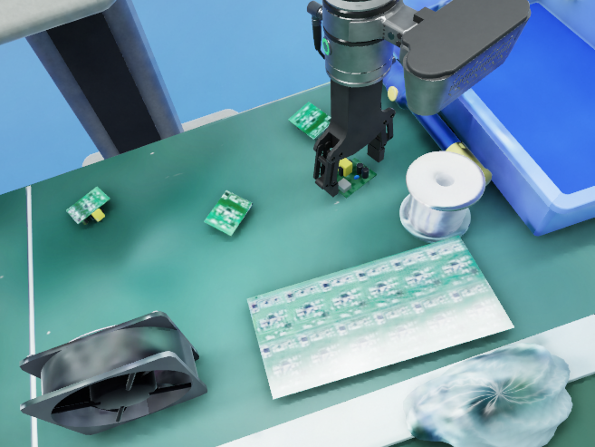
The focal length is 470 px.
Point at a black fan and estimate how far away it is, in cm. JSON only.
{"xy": [106, 400], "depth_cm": 37.9}
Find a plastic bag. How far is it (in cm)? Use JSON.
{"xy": [510, 392], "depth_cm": 37.5}
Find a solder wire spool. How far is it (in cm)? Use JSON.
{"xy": [430, 197], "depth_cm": 43.8}
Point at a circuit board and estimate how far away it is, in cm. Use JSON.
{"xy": [310, 127], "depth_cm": 57.5}
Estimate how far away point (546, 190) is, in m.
0.41
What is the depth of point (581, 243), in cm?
45.4
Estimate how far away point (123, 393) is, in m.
0.38
